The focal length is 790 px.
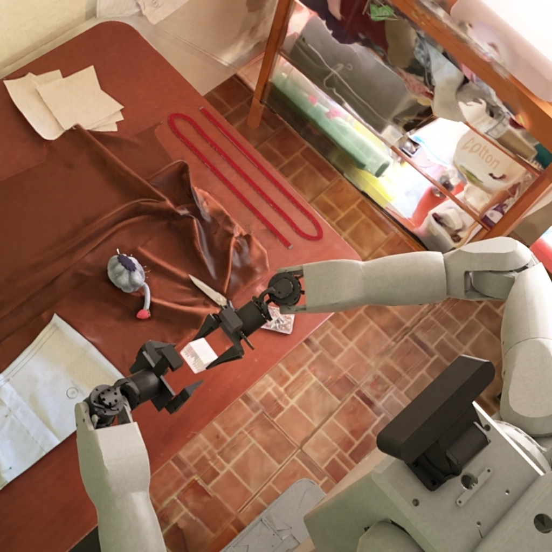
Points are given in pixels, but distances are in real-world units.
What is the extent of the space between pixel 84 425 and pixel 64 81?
1046mm

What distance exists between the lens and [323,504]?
4.103ft

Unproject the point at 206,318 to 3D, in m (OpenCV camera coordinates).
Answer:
(-0.138, 0.085, 1.582)

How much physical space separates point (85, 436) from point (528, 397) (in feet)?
2.406

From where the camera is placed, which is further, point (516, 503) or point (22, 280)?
point (22, 280)

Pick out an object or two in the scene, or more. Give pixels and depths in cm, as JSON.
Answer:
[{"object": "grey pincushion", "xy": [119, 270], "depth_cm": 178.4}, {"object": "black handled scissors", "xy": [208, 289], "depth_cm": 187.5}, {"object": "measuring tape", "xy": [246, 202], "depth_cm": 200.3}, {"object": "translucent plastic box", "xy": [199, 347], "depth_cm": 157.9}]

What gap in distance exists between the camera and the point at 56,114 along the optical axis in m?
2.003

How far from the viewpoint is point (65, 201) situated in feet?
6.275

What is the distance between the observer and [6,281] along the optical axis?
1803 millimetres

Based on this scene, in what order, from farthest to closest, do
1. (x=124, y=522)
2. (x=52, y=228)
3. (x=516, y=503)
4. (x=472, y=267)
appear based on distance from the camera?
(x=52, y=228) > (x=472, y=267) > (x=124, y=522) > (x=516, y=503)

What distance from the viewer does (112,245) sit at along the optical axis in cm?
188.7

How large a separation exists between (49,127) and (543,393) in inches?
53.66

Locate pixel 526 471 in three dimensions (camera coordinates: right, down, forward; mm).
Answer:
(331, 258, 1047)

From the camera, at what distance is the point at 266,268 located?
76.06 inches

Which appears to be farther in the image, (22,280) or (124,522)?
(22,280)

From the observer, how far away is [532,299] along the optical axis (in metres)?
1.383

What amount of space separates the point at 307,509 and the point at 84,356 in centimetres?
91.5

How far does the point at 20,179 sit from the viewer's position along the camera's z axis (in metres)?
1.916
